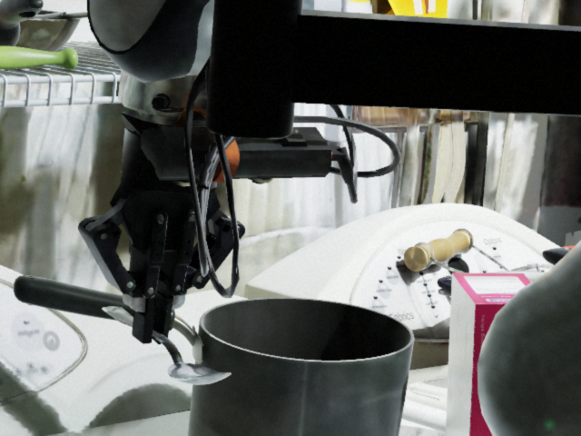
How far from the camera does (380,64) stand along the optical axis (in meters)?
0.586

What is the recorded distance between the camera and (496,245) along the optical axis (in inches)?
88.98

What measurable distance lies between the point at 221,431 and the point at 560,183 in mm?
1353

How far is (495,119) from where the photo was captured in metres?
2.822

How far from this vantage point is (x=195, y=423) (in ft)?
5.731

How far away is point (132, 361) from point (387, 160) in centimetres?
86.2

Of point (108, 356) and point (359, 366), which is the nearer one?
point (359, 366)

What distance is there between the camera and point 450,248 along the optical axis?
216.3 cm

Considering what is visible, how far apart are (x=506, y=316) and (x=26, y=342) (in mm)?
783

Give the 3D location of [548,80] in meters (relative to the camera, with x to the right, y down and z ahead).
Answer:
(0.075, -0.040, 0.603)

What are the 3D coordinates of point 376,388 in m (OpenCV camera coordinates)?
(0.071, 0.141, 1.712)

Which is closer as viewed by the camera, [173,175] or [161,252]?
[173,175]

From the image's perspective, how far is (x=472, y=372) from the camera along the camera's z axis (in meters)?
1.737

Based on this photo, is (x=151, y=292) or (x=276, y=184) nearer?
(x=151, y=292)

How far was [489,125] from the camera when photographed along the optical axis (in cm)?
281.5

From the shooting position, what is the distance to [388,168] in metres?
1.548

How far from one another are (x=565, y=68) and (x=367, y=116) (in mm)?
1982
